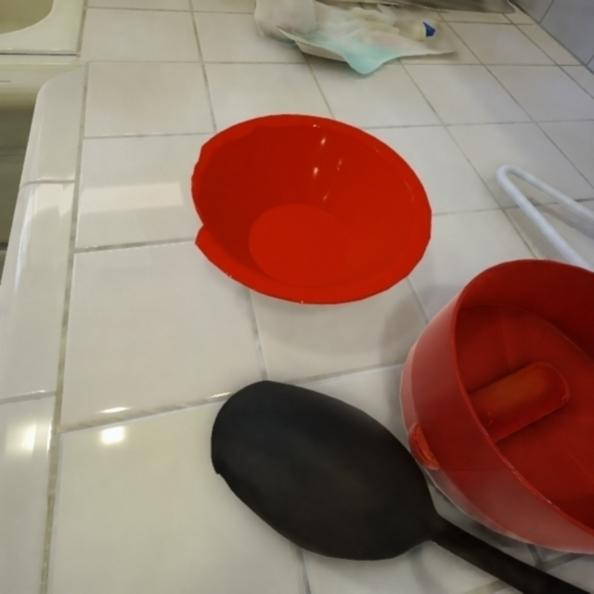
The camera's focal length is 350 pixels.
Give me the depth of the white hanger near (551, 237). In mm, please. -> Approx. 260 millimeters.
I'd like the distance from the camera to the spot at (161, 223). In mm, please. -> Approx. 245 millimeters.
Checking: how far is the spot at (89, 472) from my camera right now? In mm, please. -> Approx. 166 millimeters.
